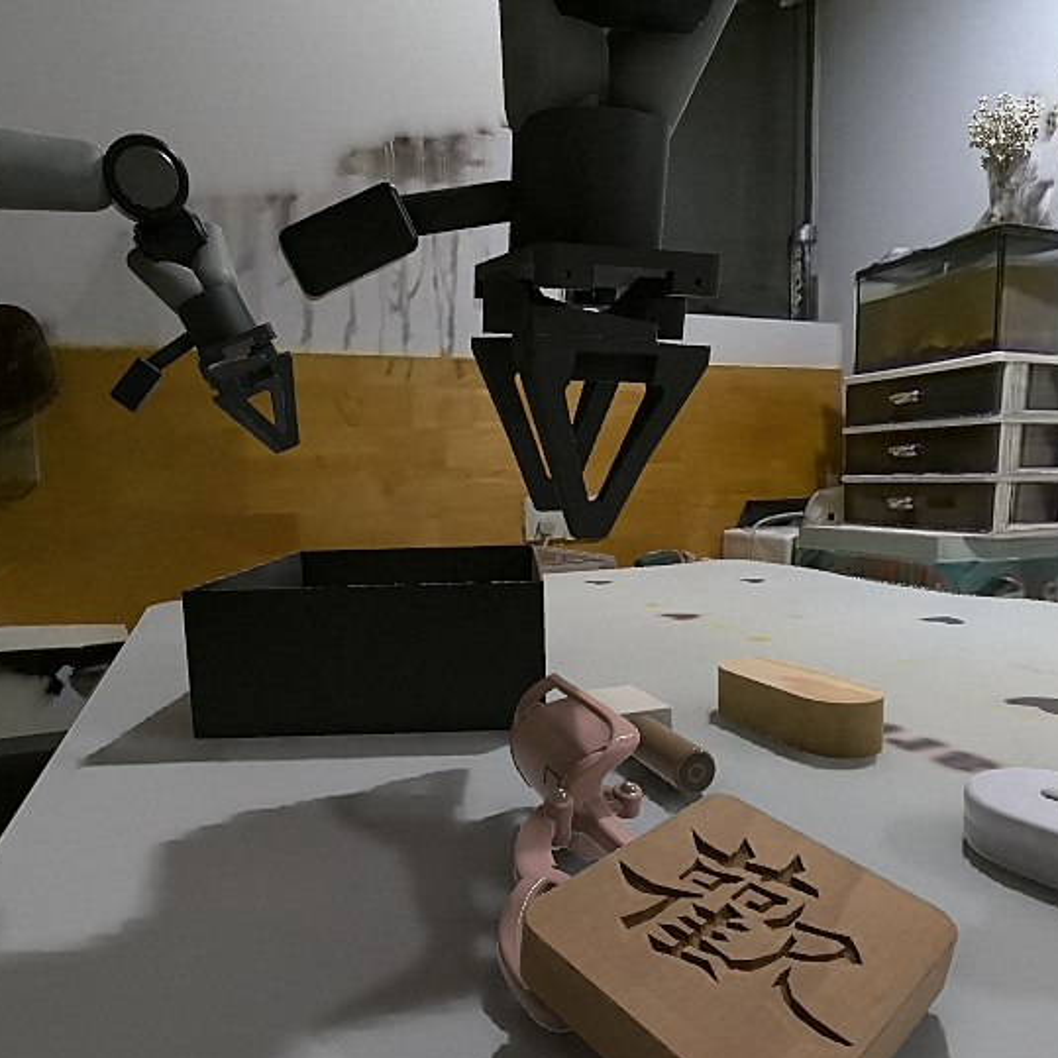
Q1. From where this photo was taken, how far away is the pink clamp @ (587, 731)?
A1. around 9.5 inches

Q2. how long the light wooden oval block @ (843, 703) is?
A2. around 3.0 inches

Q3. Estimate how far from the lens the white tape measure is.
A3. around 8.5 inches

